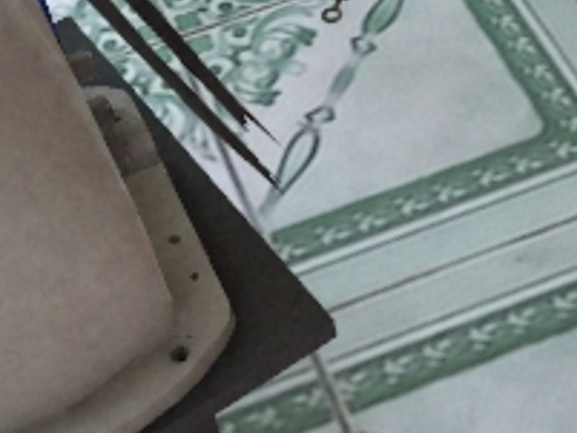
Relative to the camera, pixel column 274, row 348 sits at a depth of 61.6 cm.
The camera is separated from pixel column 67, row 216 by 57.6 cm.
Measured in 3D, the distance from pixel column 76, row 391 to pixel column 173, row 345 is 4.3 cm.
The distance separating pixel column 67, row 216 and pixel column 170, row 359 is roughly 7.6 cm.
